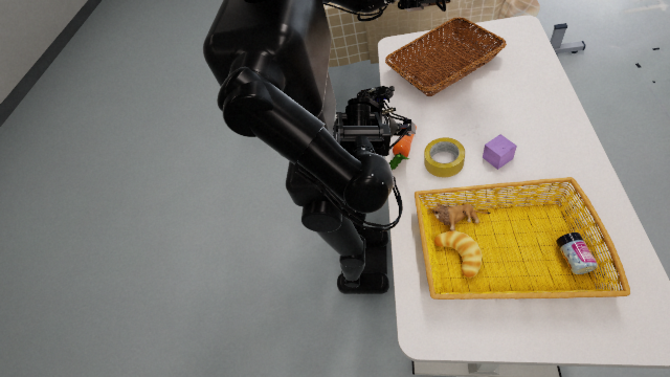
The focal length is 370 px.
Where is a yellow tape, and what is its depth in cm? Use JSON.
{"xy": [455, 146], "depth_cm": 104.2}
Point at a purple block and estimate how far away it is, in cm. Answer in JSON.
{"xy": [500, 146], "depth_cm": 99.5}
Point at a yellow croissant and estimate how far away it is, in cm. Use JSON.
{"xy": [472, 253], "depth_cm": 85.9}
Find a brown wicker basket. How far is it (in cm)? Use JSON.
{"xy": [442, 71], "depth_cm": 129.1}
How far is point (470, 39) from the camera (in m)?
1.324
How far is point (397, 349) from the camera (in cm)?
151.0
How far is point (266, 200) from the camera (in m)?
2.090
